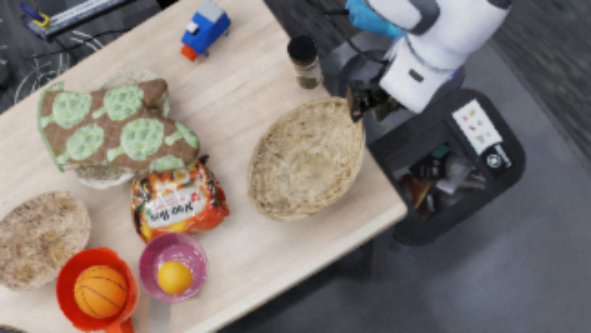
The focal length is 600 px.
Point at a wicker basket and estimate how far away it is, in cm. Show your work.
Pixel: (311, 164)
Edge pixels: (273, 122), (337, 200)
Size in pixels = sqrt((337 - 273)**2 + (200 - 122)**2) = 101 px
True size ~ 17.1 cm
Depth = focal length * true size / size in pixels = 600 * 17.1 / 101 = 101.6 cm
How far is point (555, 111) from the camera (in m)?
1.945
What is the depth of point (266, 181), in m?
1.004
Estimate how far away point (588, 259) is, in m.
1.760
